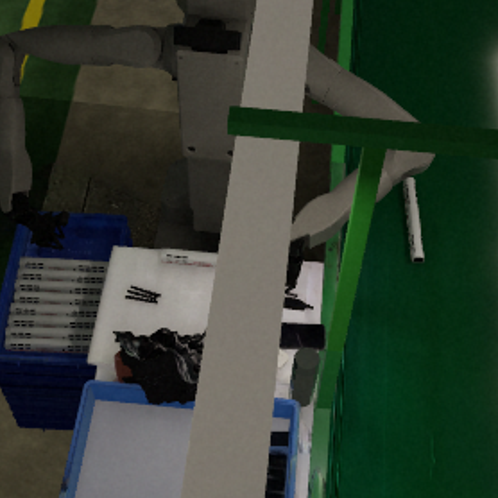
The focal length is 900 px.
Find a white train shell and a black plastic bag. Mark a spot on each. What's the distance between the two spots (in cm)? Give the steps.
White train shell: pixel (60, 344), depth ≈ 277.2 cm
Black plastic bag: pixel (158, 369), depth ≈ 225.3 cm
Gap across the image ≈ 35.0 cm
Depth gap = 277.2 - 225.3 = 51.9 cm
Distance = √(gap across the image² + depth gap²) = √(35.0² + 51.9²) = 62.6 cm
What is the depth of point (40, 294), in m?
2.876
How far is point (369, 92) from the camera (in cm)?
247.4
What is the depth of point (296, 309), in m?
2.544
